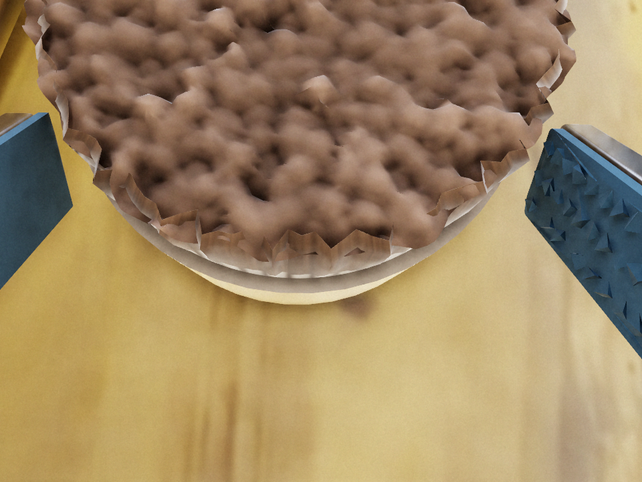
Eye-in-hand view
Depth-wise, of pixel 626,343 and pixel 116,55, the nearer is pixel 116,55.
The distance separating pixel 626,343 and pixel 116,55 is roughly 0.137m.
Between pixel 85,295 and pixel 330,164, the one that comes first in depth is pixel 330,164.
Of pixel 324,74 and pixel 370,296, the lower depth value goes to pixel 324,74.
